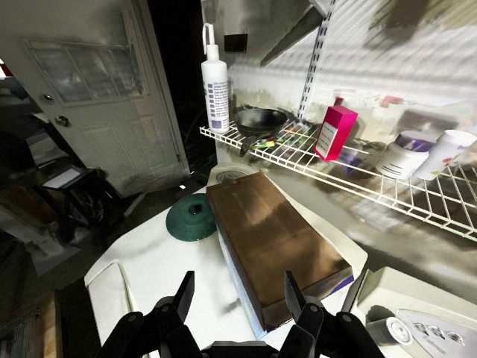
Required end-effector translation to the small black can at pixel (393,332), in cm?
right: 33.2 centimeters, down: 24.8 centimeters, forward: 15.0 centimeters
Left or right: which way must the jaws travel to line up with the cardboard box at pixel (270,237)?
right
Work out how much the end effector should move sideways and vertically to point at the surface at (256,201). Answer in cm.
right: 3.8 centimeters, up: 3.0 centimeters
Are the gripper fingertips closer than 30 centimeters to the surface at (285,215)?
yes
Along the viewing direction, how far away is the cardboard box at pixel (270,237), in cm?
around 27.5 centimeters
How far are the fingers' ends from the surface at (248,131), in cm?
around 43.6 centimeters
fingertips to the surface at (256,201), forward component along the tool axis only, in cm?
around 18.8 centimeters
